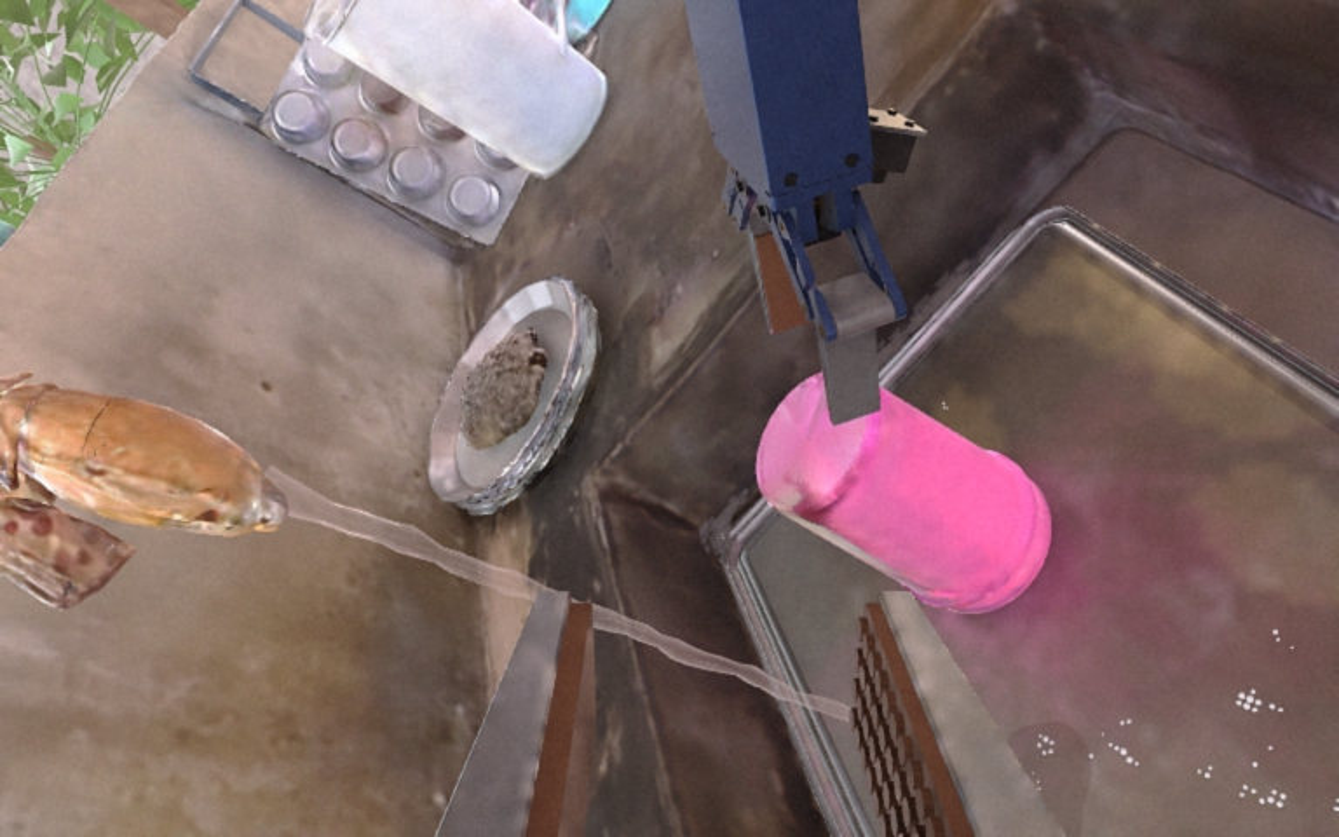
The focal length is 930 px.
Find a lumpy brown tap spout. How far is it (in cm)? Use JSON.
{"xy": [28, 422], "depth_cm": 22.0}
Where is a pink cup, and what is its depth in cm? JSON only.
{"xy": [958, 522], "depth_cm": 45.6}
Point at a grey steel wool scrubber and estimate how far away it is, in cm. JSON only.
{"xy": [487, 400], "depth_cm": 76.2}
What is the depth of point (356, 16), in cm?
88.0
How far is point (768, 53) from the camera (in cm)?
30.6
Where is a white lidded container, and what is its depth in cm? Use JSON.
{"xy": [455, 75], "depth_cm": 93.2}
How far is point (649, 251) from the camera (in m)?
0.766
